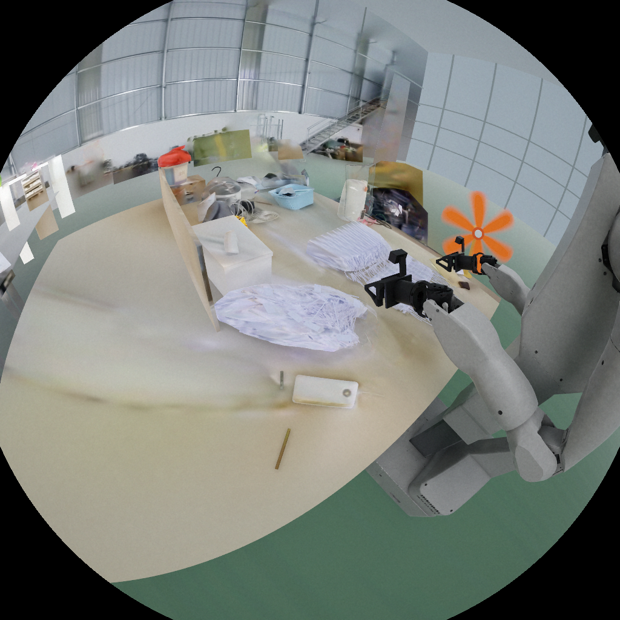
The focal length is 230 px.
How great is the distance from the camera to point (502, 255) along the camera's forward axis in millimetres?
815

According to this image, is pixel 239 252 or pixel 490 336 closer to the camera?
pixel 490 336

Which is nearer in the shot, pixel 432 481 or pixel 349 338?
pixel 349 338

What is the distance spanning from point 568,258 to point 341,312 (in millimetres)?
588

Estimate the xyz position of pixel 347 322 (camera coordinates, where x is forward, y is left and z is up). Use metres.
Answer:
(0.641, -0.103, -0.034)

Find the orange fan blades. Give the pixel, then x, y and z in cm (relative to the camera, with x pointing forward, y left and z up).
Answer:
[494,225], at (78.1, -84.4, 38.5)

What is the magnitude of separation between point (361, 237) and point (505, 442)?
1.041 metres

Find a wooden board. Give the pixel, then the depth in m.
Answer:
(191,237), 0.465 m

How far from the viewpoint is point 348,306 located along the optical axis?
0.670 m

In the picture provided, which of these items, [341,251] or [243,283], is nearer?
[243,283]

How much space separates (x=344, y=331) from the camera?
1.916 ft

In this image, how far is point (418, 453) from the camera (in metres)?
0.843

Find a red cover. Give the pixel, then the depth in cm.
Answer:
[175,155], 106.9 cm

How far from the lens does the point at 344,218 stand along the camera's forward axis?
4.150ft

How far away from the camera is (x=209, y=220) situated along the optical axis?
964 millimetres

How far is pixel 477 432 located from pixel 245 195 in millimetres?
1690

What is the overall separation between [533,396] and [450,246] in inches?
34.14

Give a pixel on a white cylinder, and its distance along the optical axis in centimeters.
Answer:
(354,186), 102.4 centimeters

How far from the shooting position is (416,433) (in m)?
0.905

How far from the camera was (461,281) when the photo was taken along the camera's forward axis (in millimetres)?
963

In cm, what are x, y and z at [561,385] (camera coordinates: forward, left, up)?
(28.9, -58.0, -17.4)
